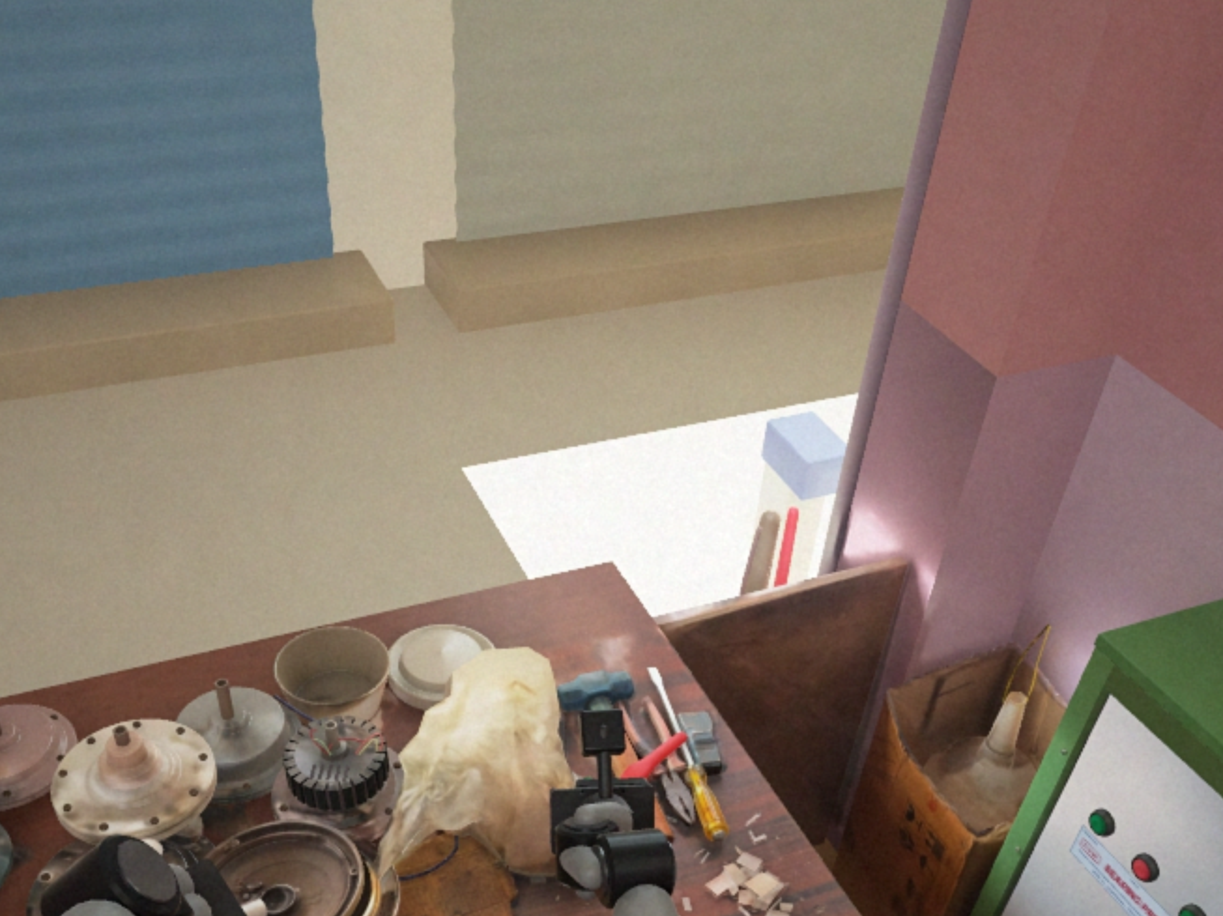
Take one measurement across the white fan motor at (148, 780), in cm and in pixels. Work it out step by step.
Real size ≈ 17.4 cm
Edges: (50, 786), (216, 776)
Apparent size = √((216 - 50)² + (786 - 776)²) = 166 px
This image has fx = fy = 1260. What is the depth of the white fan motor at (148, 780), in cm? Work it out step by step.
Distance from the camera = focal length × real size / apparent size = 1260 × 17.4 / 166 = 132.1 cm
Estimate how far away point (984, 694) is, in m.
2.163
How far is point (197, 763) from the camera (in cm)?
139.2
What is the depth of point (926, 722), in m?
2.129
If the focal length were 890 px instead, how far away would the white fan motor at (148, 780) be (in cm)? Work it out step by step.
Distance from the camera = focal length × real size / apparent size = 890 × 17.4 / 166 = 93.3 cm
